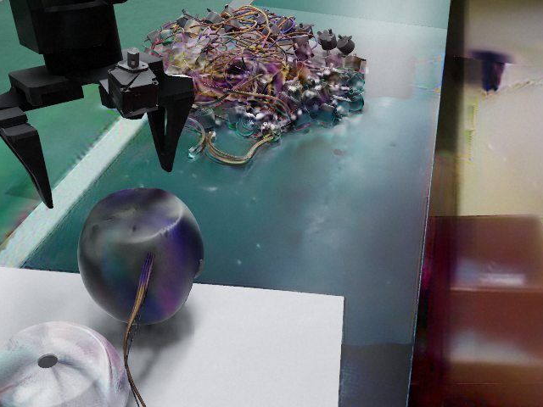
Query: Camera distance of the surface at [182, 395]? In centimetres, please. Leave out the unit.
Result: 50.3
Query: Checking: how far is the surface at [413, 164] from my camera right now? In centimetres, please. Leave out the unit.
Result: 79.2
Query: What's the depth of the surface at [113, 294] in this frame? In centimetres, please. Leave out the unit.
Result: 50.4
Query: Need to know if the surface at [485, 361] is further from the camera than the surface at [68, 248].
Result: yes
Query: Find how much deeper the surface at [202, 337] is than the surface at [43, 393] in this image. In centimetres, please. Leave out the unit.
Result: 10.2
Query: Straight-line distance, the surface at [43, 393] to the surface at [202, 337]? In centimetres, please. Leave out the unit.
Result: 14.2
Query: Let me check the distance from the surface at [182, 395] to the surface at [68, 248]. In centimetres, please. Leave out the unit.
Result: 21.9
